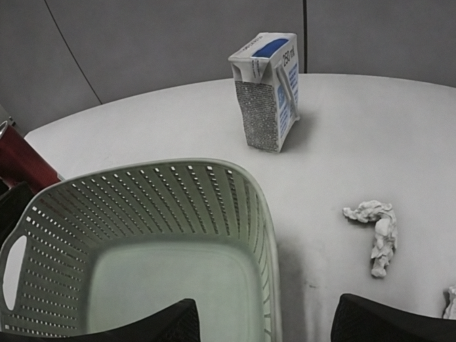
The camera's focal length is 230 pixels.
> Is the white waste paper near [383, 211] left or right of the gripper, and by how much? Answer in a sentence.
Measured sideways from the fingers, the position of the white waste paper near [383, 211] is 96 mm to the right.
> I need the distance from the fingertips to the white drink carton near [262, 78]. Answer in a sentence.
The white drink carton near [262, 78] lies roughly 165 mm from the fingertips.
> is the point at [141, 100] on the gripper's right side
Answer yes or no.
no
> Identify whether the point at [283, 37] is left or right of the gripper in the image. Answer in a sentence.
From the hand's current position, the point at [283, 37] is to the right.
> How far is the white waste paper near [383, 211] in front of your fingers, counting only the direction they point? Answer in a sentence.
Along the gripper's pointing direction, the white waste paper near [383, 211] lies ahead of the fingertips by 81 mm.
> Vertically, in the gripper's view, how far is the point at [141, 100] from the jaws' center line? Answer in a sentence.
Viewed through the wrist-mounted camera, the point at [141, 100] is displaced vertically from the gripper's boresight by 220 mm up.
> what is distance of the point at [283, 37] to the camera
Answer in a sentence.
The distance from the camera to the point at [283, 37] comes out to 175 mm.
